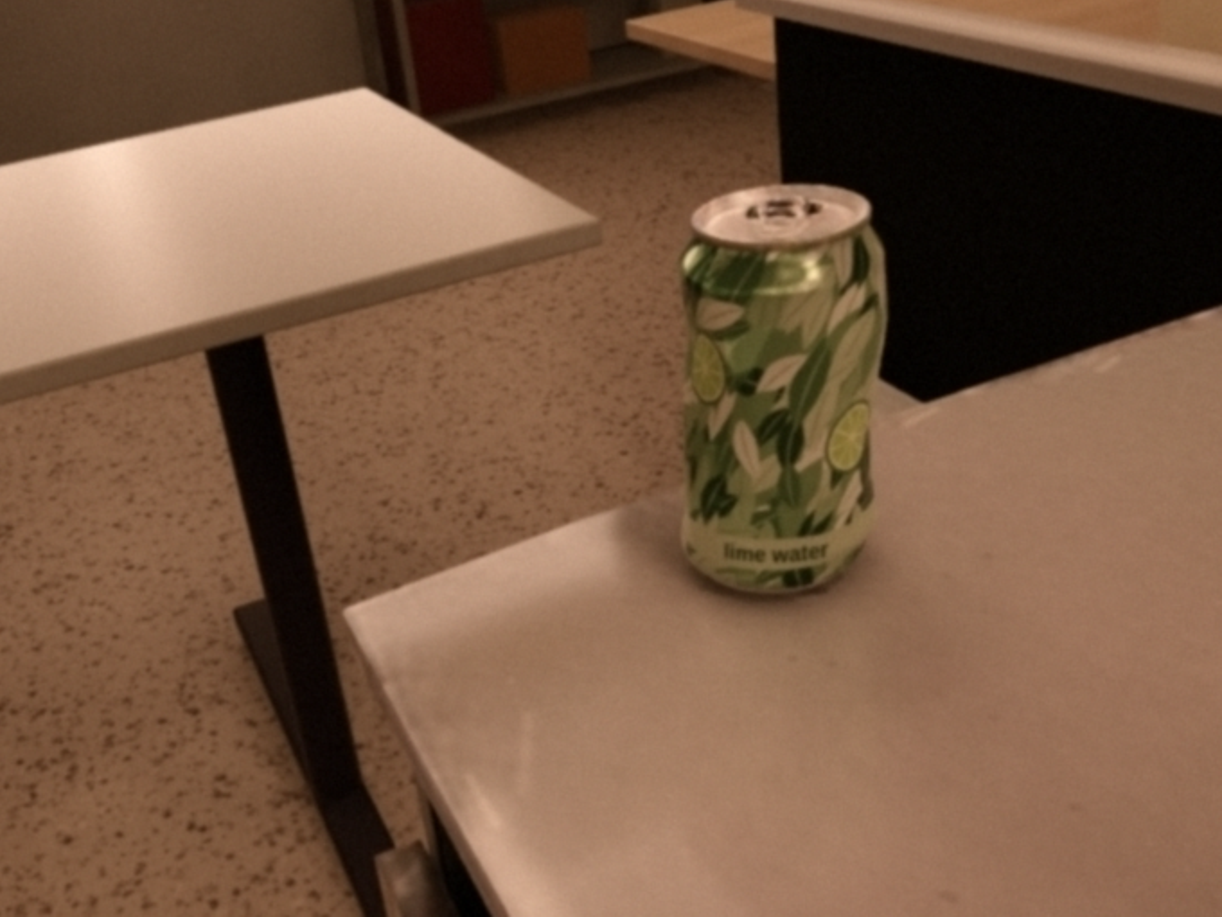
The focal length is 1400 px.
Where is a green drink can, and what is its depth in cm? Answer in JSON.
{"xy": [793, 284], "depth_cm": 39.7}
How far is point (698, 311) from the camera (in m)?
0.421
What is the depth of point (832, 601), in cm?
44.7
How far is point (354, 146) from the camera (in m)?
1.546
